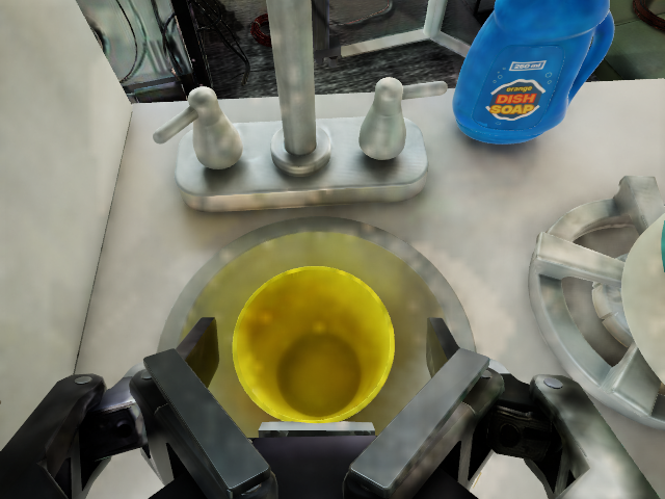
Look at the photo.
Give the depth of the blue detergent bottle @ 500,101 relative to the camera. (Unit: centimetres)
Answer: Close to 26 cm.
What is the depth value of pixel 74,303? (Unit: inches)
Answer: It's about 9 in away.
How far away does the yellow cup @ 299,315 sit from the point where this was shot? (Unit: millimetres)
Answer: Estimated at 260 mm.
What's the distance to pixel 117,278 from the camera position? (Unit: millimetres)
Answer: I'd estimate 245 mm.
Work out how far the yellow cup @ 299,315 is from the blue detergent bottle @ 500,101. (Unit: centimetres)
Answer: About 18 cm apart.
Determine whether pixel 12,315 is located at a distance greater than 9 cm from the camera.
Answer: yes
